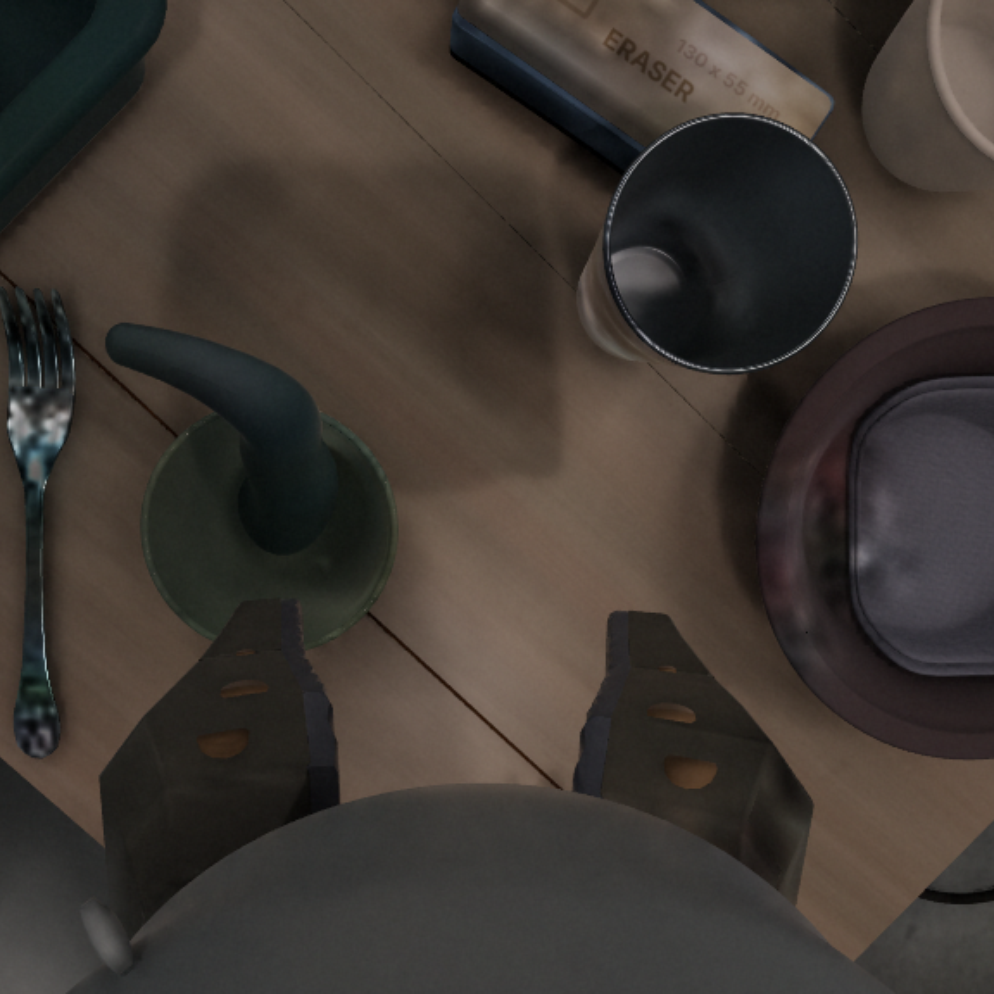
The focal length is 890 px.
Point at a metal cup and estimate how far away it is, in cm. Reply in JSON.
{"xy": [706, 264], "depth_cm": 33.3}
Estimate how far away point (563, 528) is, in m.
0.36
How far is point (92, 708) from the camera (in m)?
0.36
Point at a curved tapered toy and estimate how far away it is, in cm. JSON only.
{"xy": [273, 440], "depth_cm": 23.1}
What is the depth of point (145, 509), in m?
0.27
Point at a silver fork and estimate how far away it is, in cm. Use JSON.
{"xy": [40, 727], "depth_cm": 35.3}
